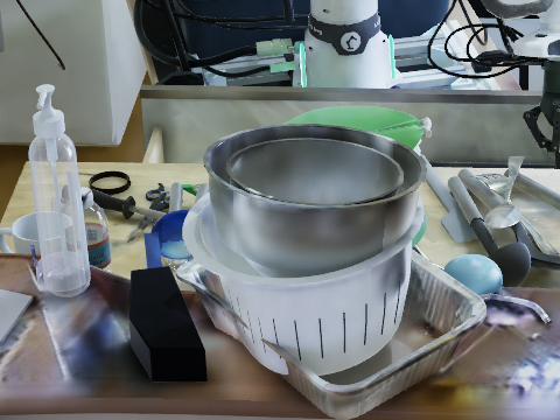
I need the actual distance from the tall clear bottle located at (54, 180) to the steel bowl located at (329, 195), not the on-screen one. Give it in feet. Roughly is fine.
Straight line: 1 ft.
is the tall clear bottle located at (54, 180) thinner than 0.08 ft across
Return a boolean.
false
